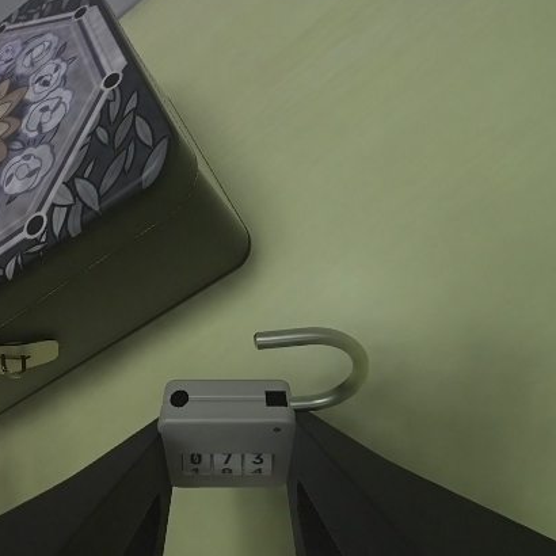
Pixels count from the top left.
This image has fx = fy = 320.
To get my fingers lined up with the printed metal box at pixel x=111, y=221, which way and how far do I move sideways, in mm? 28 millimeters left.
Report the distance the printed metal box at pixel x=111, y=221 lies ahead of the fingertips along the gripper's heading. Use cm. About 0.9 centimeters.
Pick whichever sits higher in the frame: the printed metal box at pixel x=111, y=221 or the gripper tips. The printed metal box at pixel x=111, y=221.
